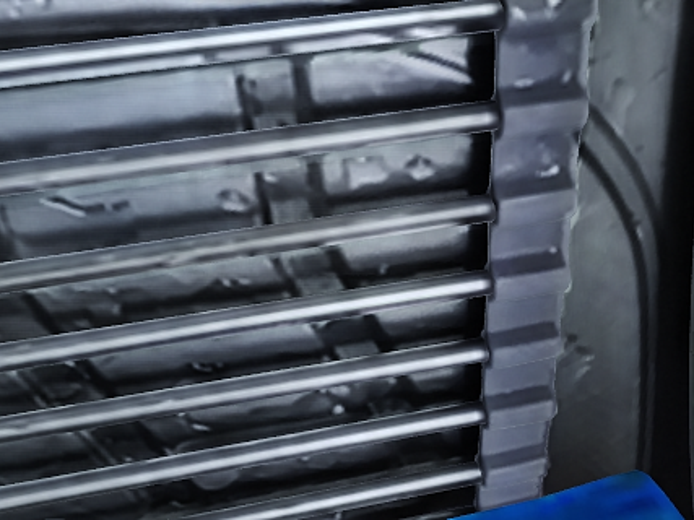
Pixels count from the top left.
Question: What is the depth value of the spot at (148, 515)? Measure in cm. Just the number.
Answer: 22.2

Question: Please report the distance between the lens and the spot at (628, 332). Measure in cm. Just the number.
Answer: 22.2

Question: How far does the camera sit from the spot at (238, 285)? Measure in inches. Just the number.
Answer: 7.4

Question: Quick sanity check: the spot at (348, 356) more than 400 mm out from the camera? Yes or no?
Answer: No

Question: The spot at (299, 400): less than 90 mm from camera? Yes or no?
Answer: No

